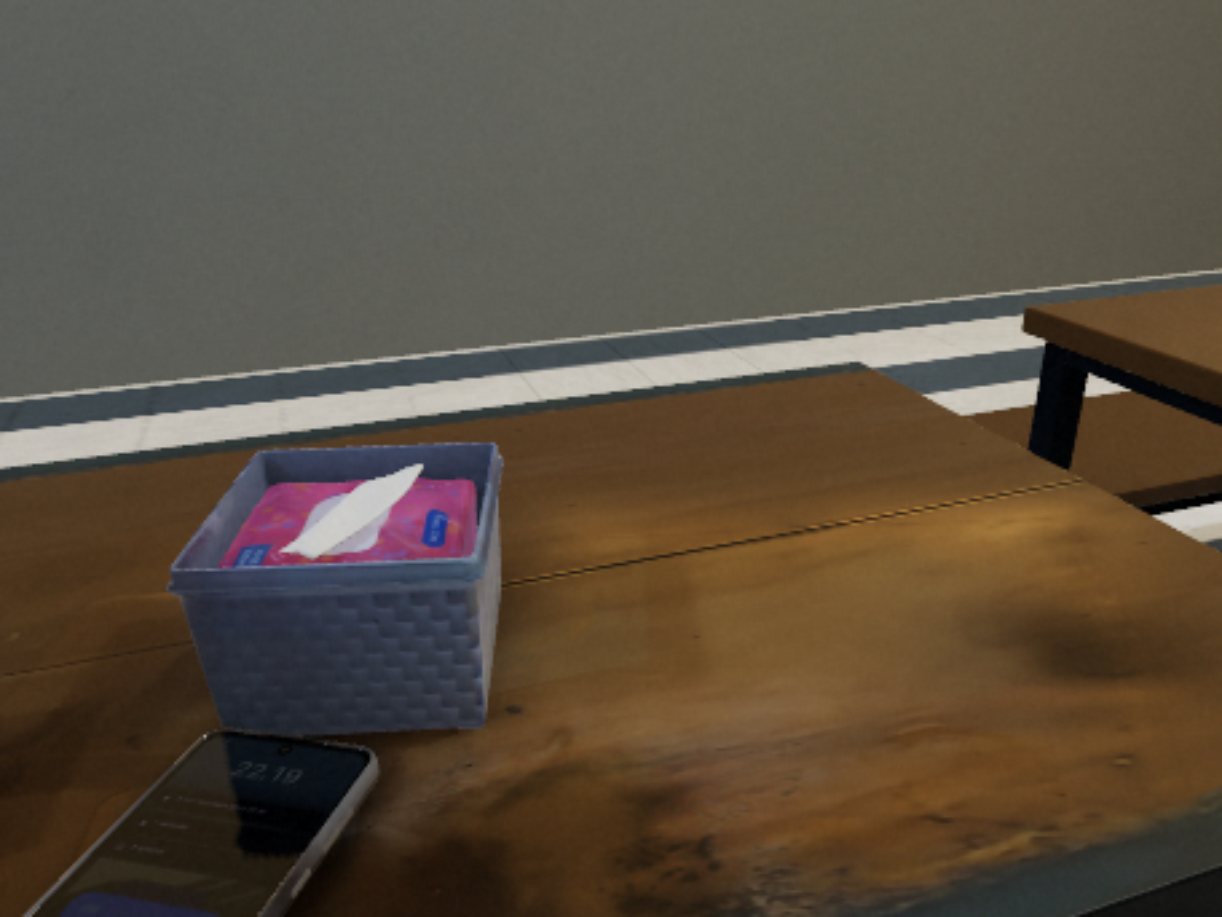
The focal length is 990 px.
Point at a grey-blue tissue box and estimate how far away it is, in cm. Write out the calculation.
Pixel: (430, 655)
Edges: (179, 597), (500, 585)
Apparent size = √((500 − 179)² + (597 − 585)²) = 321 px
Physical size ≈ 14.3 cm
Depth = focal length × physical size ÷ apparent size = 990 × 14.3 ÷ 321 = 44.1 cm
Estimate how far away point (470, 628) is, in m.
0.415
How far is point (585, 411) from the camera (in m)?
0.814
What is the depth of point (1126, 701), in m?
0.456
